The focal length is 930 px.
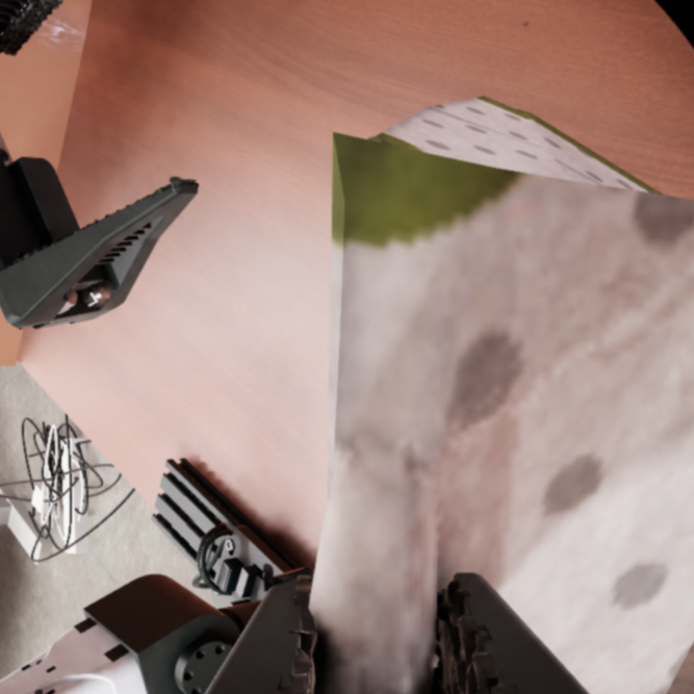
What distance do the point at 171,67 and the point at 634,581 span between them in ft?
2.546

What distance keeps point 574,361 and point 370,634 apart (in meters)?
0.041

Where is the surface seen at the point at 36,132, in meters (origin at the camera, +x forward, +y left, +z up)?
(0.958, 0.321, 0.222)

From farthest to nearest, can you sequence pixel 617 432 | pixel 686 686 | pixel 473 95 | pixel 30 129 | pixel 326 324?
pixel 30 129
pixel 326 324
pixel 473 95
pixel 686 686
pixel 617 432

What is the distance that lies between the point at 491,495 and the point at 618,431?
21 millimetres

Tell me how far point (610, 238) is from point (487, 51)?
49.5 centimetres

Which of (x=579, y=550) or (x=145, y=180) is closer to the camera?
(x=579, y=550)

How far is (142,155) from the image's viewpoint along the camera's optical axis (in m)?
0.862

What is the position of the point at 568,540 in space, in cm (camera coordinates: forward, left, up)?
(12.4, -2.9, -2.6)

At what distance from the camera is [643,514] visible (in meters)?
0.128

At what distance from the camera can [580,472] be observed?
11.9cm

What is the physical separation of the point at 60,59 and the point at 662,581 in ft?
3.060

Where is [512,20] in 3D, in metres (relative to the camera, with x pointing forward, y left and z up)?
(0.556, -0.098, 0.194)

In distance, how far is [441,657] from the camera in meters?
0.109

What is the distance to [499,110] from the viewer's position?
40.8 cm

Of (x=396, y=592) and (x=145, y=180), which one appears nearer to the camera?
(x=396, y=592)

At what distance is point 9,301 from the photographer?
1.098 ft

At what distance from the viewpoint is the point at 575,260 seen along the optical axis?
10.5 centimetres

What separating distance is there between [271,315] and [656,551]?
0.596 m

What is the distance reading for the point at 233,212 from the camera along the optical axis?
29.76 inches

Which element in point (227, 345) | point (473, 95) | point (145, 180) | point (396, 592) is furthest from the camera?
point (145, 180)

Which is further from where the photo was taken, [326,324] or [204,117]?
[204,117]

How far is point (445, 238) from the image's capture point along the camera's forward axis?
100mm
